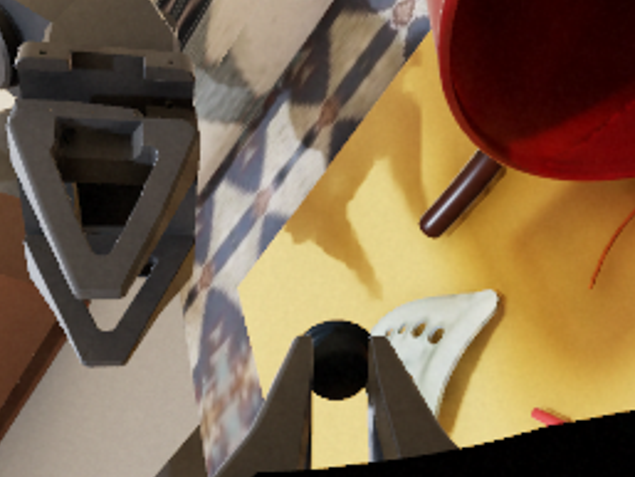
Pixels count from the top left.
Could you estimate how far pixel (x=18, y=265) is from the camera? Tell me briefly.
Pixel (x=18, y=265) is at a depth of 1895 millimeters.
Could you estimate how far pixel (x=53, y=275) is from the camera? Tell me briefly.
Pixel (x=53, y=275) is at a depth of 264 millimeters.
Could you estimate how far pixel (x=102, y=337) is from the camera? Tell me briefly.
Pixel (x=102, y=337) is at a depth of 241 millimeters.
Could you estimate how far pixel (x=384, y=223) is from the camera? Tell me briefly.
Pixel (x=384, y=223) is at a depth of 318 millimeters.
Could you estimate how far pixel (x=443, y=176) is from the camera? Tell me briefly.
Pixel (x=443, y=176) is at a depth of 297 millimeters.
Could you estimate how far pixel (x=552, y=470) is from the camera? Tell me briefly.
Pixel (x=552, y=470) is at a depth of 17 millimeters.
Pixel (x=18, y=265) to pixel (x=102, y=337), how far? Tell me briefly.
The estimated distance from pixel (x=102, y=337) to pixel (x=18, y=265) is 1813 millimeters.
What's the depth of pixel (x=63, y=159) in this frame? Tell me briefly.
Pixel (x=63, y=159) sits 249 millimeters from the camera.
